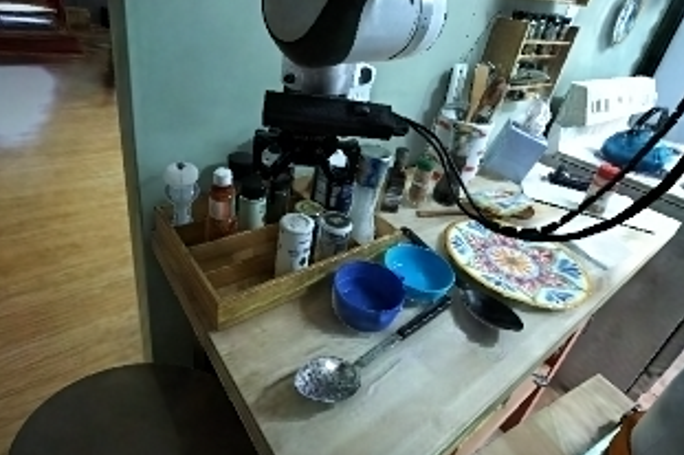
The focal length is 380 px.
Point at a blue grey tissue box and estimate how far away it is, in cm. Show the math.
Position in the image: (515, 154)
Endpoints: (495, 137), (534, 165)
Apparent span = √((534 − 495)² + (165 − 137)²) = 48 px
Actual span ≈ 13.0 cm
Depth = focal length × actual span / apparent span = 380 × 13.0 / 48 = 102.9 cm
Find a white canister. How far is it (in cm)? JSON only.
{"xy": [293, 247], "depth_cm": 56.0}
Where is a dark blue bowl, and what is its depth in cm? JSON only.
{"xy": [374, 304], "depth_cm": 60.3}
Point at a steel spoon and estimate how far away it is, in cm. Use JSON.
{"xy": [333, 390], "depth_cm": 45.9}
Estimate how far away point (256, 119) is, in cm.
73.6
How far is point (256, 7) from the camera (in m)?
0.638
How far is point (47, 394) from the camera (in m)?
1.302
